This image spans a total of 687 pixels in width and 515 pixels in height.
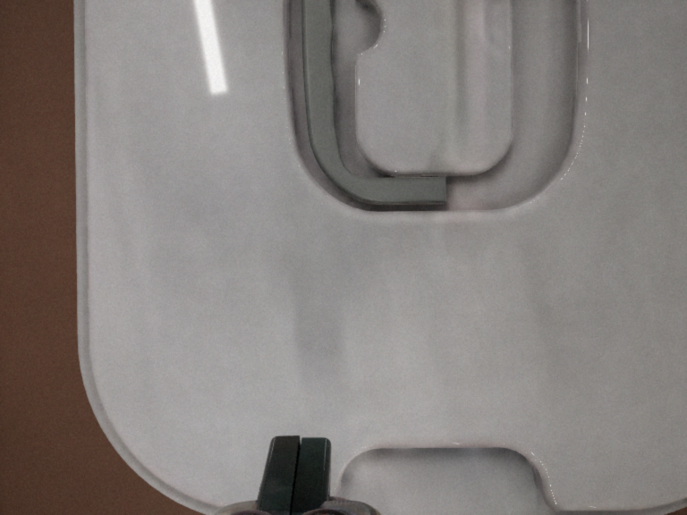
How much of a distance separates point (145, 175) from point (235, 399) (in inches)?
3.06

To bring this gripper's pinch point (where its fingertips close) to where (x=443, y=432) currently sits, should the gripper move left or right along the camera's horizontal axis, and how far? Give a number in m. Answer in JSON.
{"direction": "right", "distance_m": 0.042}

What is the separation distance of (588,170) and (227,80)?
120mm

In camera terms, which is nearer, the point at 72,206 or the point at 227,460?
the point at 227,460

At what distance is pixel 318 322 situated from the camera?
0.20 m

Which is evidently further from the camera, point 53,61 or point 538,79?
point 53,61

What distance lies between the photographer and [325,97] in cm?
20.0

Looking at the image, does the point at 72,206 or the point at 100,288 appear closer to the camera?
the point at 100,288

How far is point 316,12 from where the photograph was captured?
0.658ft

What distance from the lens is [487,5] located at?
7.83 inches

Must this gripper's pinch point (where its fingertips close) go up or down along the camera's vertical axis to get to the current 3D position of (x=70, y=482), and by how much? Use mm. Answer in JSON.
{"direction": "down", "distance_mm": 75}

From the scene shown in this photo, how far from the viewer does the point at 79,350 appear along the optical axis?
207mm

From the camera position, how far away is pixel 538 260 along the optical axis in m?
0.20

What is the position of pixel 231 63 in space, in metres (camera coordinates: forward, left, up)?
(0.199, 0.037, 0.063)

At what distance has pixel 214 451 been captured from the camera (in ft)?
0.65

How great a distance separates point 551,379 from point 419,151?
8.4cm

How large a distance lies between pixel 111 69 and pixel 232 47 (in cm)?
3.9

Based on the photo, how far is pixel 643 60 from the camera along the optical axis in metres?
0.20

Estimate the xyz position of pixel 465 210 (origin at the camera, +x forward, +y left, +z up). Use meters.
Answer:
(0.201, -0.040, 0.015)

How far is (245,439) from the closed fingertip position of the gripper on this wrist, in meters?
0.04

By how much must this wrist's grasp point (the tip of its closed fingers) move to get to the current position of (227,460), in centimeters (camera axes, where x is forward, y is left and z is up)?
(3.9, 2.7, -0.8)

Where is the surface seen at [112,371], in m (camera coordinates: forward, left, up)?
(0.197, 0.074, -0.037)

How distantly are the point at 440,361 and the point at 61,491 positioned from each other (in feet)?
0.91

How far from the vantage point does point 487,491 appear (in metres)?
0.20

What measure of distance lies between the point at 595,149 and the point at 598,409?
8.3 cm
